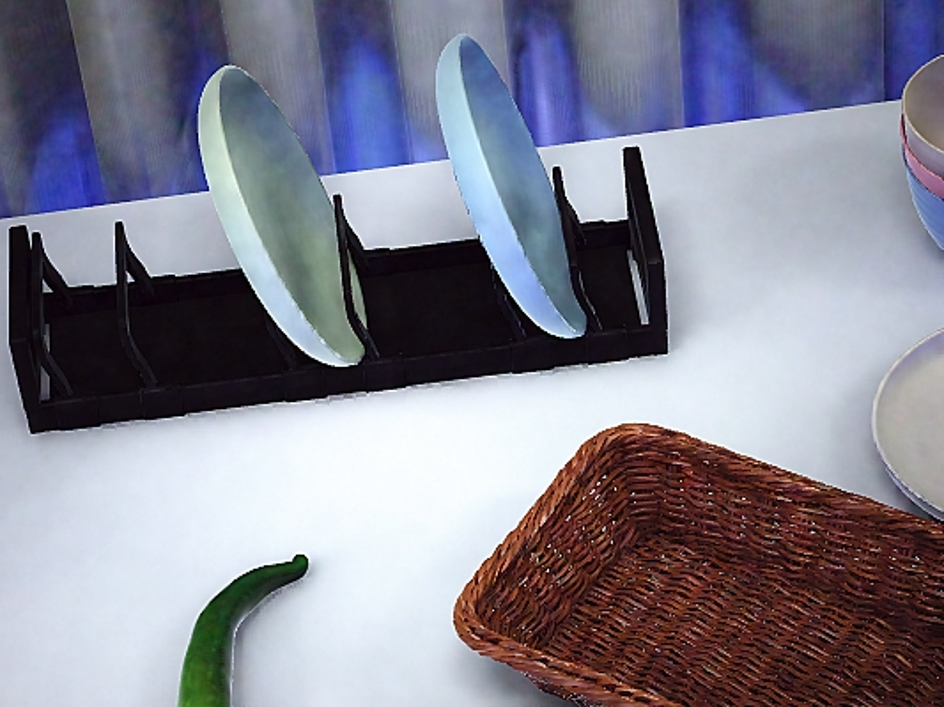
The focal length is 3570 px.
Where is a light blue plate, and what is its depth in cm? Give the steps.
Position in the image: (525, 202)
Edges: (448, 44), (565, 338)
Apparent size = √((565 - 448)² + (338 - 44)²) = 316 px
True size ≈ 18.6 cm
Distance from the camera = focal length × true size / apparent size = 3570 × 18.6 / 316 = 210.1 cm
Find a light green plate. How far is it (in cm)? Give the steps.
Position in the image: (275, 236)
Edges: (212, 76), (347, 365)
Apparent size = √((347 - 212)² + (365 - 76)²) = 319 px
True size ≈ 18.8 cm
Distance from the camera = focal length × true size / apparent size = 3570 × 18.8 / 319 = 210.4 cm
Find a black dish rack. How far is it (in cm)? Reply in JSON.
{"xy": [422, 316], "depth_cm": 220.5}
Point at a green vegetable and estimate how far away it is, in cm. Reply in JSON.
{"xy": [206, 661], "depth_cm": 196.5}
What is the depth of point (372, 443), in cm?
213.3
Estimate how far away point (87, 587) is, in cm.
206.4
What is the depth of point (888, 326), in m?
2.17
